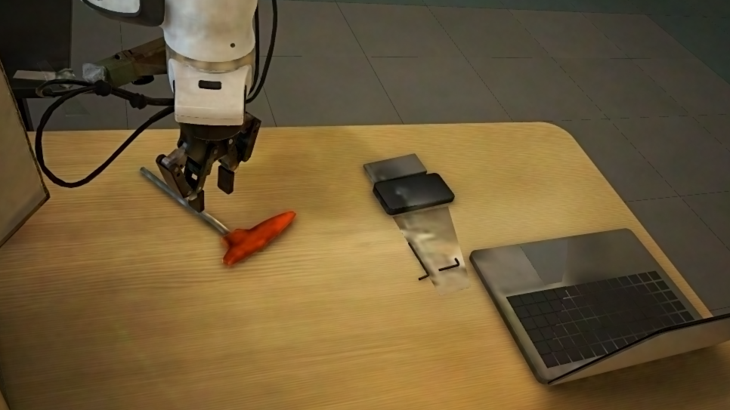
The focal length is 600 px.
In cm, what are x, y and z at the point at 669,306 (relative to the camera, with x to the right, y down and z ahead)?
(42.0, 14.0, 82.3)

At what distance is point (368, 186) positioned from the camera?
35.48 inches

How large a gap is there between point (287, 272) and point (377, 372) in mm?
172

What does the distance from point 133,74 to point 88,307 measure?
263 millimetres

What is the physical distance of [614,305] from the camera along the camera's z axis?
805mm

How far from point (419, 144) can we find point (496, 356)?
1.312 feet

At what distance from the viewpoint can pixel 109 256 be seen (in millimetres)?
724

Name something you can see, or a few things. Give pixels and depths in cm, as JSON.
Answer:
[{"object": "phone", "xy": [400, 189], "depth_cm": 89.2}, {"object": "laptop", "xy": [579, 315], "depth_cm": 78.1}]

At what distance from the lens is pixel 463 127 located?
1.060 m

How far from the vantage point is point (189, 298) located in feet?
2.305

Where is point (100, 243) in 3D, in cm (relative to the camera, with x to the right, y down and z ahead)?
(-32.3, 4.7, 73.5)

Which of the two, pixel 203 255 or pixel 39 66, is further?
pixel 39 66

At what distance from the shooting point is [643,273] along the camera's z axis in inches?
33.86

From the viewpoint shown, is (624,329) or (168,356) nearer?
(168,356)

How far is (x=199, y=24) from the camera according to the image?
0.547 m

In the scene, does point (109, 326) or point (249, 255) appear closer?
point (109, 326)

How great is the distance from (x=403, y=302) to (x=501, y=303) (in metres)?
0.127

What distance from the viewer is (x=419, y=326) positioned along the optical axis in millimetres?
735
